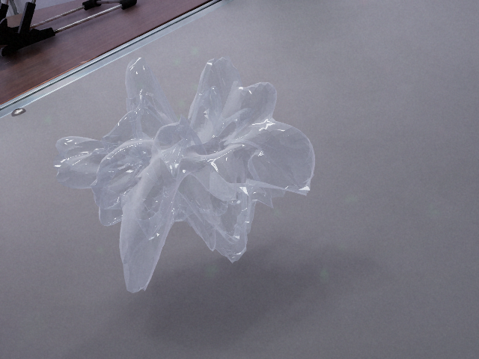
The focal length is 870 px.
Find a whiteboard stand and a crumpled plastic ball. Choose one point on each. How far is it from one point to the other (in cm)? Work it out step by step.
Whiteboard stand: at (16, 37), depth ~ 95.1 cm
Crumpled plastic ball: at (125, 181), depth ~ 23.9 cm
Gap across the image ~ 26.5 cm
Depth gap = 95.1 - 23.9 = 71.2 cm
Distance = sqrt(gap across the image**2 + depth gap**2) = sqrt(26.5**2 + 71.2**2) = 76.0 cm
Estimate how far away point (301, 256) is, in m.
0.259
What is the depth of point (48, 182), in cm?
41.7
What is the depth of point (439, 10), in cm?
50.3
